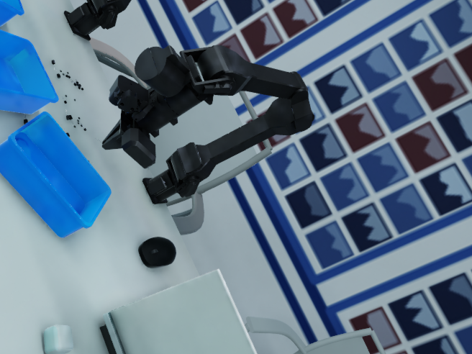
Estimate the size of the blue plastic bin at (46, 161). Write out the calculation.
Physical span: about 19.1 cm
Opposite edges: (14, 131), (93, 222)
Apparent span = sqrt((93 - 14)^2 + (222 - 131)^2) = 121 px
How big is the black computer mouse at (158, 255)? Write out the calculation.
Physical span: about 6.0 cm
Opposite edges: (152, 237), (162, 266)
Apparent span = sqrt((162 - 152)^2 + (266 - 237)^2) = 31 px
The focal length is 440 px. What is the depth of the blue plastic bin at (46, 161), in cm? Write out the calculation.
Depth = focal length * physical span / apparent span = 440 * 19.1 / 121 = 69.5 cm
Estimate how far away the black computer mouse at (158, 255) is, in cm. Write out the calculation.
Depth = focal length * physical span / apparent span = 440 * 6.0 / 31 = 85.2 cm
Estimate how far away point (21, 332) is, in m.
0.519
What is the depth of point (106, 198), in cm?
71.9
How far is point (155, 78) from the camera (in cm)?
65.0
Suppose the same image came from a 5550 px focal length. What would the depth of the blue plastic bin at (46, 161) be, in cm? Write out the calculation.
Depth = focal length * physical span / apparent span = 5550 * 19.1 / 121 = 876.1 cm
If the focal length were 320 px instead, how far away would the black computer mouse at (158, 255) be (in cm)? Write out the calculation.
Depth = focal length * physical span / apparent span = 320 * 6.0 / 31 = 61.9 cm
